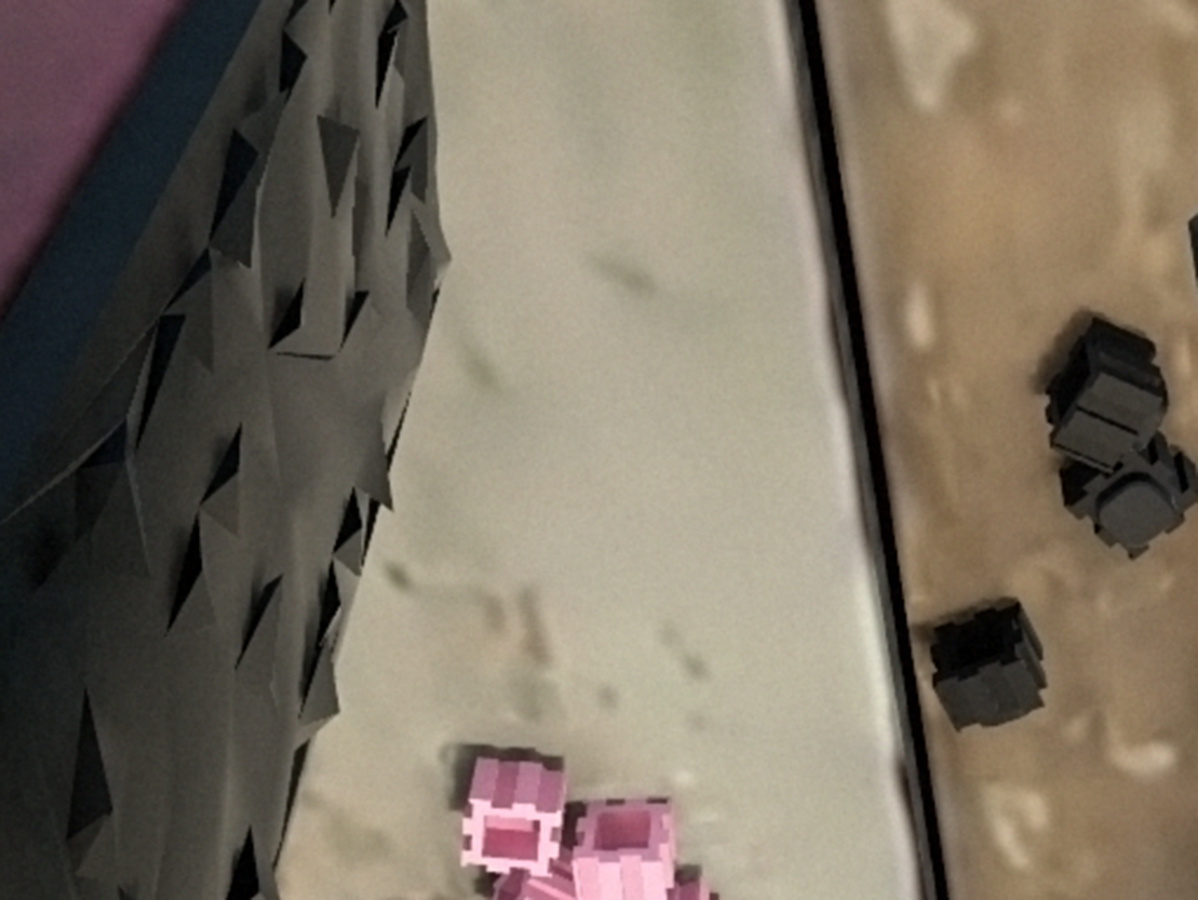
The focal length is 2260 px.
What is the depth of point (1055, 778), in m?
0.195
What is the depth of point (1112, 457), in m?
0.168
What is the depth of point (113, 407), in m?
0.049
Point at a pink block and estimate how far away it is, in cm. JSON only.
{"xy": [630, 877], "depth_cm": 19.1}
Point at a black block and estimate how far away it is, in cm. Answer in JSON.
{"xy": [1126, 386], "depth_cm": 16.4}
